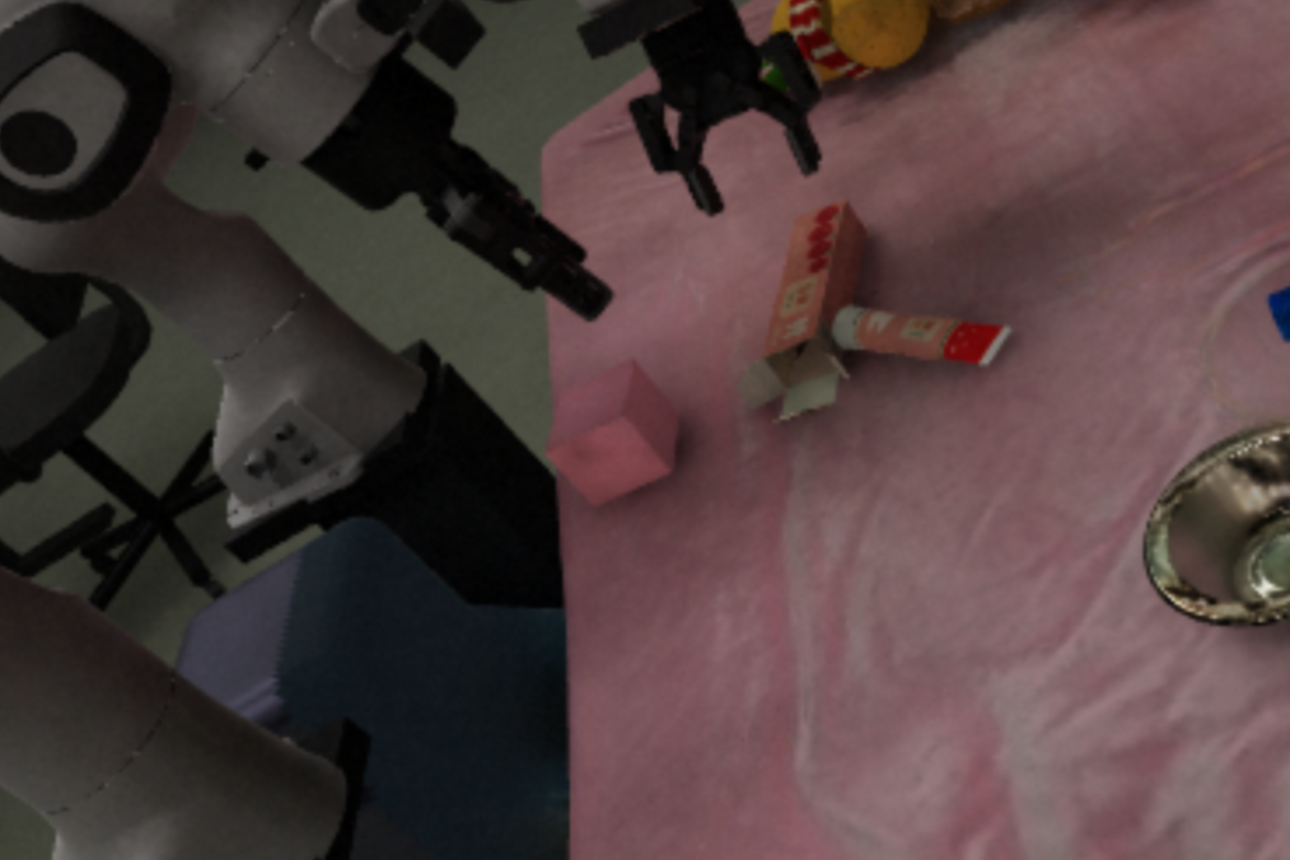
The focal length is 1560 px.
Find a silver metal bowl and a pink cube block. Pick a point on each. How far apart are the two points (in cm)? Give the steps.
Silver metal bowl: pixel (1270, 554), depth: about 79.3 cm
Pink cube block: pixel (613, 459), depth: about 114.3 cm
Gap in the image plane: about 39.0 cm
Depth gap = 114.3 - 79.3 = 35.0 cm
Straight-line distance = sqrt(gap in the image plane^2 + depth gap^2) = sqrt(39.0^2 + 35.0^2) = 52.4 cm
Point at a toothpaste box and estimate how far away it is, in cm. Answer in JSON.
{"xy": [795, 312], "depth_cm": 114.7}
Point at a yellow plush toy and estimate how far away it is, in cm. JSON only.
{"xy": [830, 15], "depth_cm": 143.8}
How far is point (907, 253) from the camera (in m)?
1.20
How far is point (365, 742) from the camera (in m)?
1.10
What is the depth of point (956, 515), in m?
0.95
